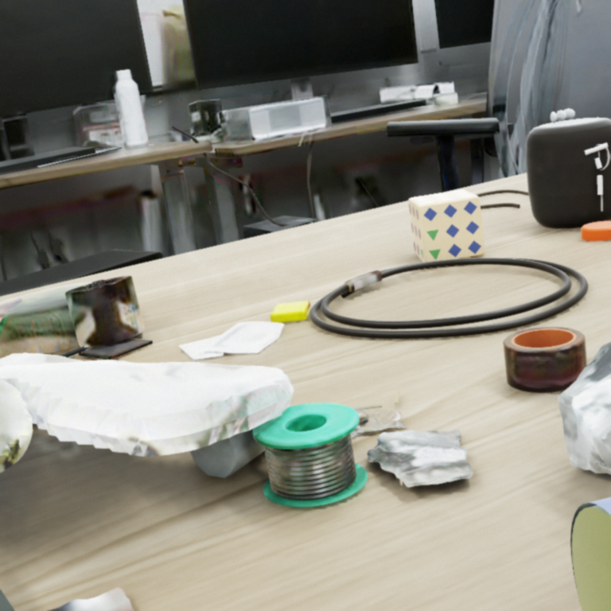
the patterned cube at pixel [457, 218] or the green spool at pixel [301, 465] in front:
the green spool
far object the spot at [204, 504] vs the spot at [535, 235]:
the spot at [535, 235]
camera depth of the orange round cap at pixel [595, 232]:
810 millimetres
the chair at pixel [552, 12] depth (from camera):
1884 millimetres
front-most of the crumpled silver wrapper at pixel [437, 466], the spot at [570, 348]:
the crumpled silver wrapper at pixel [437, 466]
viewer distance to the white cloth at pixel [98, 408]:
383 millimetres
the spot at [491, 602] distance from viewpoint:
307 millimetres
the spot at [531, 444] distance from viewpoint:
423 millimetres
